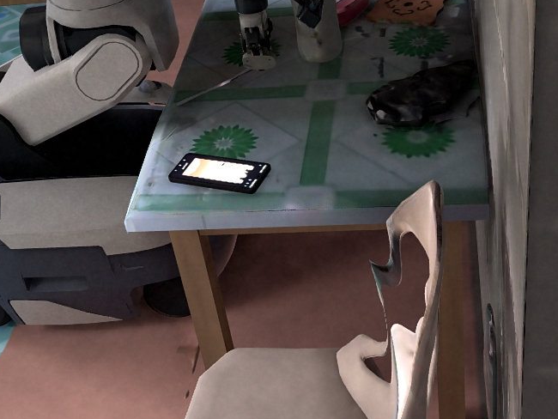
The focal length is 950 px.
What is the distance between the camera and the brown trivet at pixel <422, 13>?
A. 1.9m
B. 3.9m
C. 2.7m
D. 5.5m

A.

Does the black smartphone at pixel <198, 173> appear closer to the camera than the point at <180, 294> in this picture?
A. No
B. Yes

B.

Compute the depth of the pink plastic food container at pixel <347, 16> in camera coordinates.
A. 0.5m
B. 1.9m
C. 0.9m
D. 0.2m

B.

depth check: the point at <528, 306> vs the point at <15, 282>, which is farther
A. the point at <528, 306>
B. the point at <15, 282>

B.

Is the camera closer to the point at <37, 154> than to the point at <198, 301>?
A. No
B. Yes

A.

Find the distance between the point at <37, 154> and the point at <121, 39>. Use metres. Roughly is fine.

0.4m.

